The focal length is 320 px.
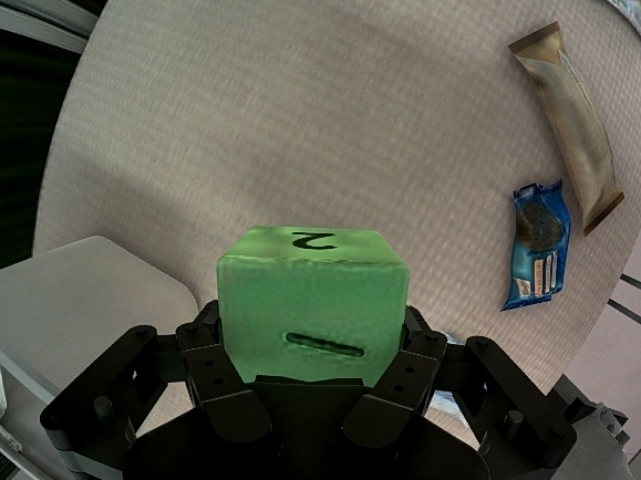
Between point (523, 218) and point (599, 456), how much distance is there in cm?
34.8

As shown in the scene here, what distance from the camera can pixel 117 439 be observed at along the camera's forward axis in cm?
5.9

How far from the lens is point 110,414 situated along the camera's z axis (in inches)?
2.48

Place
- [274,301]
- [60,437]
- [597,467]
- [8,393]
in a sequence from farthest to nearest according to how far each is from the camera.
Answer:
[597,467], [8,393], [274,301], [60,437]

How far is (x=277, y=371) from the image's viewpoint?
0.404ft

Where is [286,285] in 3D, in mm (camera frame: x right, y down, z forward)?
(-12, 16, 114)

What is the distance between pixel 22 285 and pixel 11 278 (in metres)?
0.01

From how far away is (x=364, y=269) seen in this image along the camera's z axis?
0.373ft

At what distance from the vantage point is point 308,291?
0.12m

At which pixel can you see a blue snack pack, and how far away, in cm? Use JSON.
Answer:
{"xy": [543, 281], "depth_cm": 23.0}

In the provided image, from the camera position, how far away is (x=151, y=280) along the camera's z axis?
0.741ft

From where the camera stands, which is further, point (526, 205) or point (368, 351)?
point (526, 205)

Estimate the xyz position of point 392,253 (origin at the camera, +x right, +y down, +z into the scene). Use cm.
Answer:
(2.9, 0.6, 12.8)

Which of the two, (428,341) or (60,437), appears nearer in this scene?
(60,437)

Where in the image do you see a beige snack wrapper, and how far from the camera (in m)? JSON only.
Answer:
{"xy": [588, 138], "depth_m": 0.195}

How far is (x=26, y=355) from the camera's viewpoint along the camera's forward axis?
0.10 meters

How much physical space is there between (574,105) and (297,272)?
25.6 centimetres

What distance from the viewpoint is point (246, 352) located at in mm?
121
